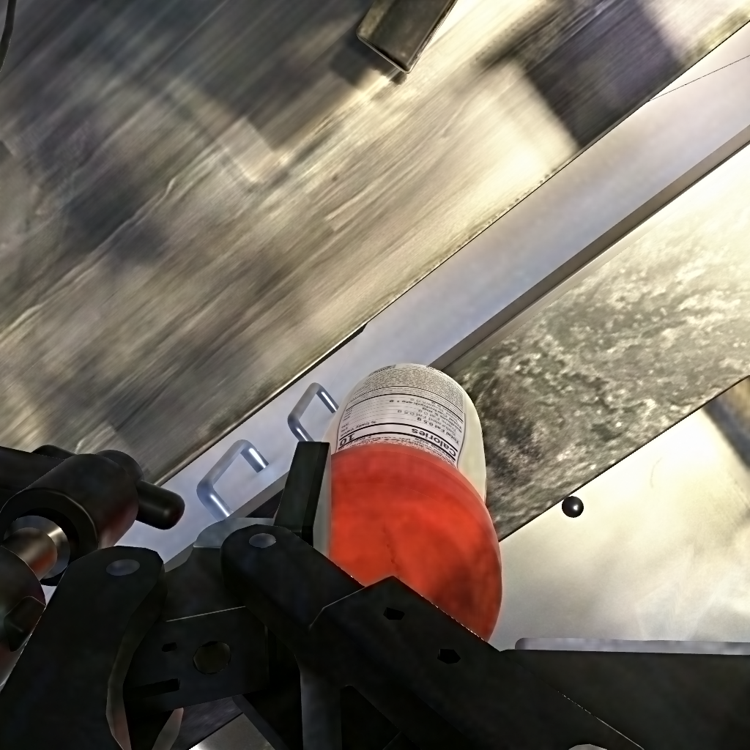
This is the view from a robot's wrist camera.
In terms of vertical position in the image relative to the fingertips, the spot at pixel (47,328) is further up.
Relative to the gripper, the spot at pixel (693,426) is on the right.
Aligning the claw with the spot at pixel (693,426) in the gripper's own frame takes 173 mm to the right and 130 mm down.
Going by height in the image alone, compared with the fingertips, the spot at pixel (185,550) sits lower.
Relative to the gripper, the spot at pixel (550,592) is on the right.
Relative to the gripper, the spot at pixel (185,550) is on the left.
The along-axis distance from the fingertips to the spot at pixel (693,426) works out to 330 mm.
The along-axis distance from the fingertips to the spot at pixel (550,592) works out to 323 mm.
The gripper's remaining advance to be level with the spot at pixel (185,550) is 233 mm.
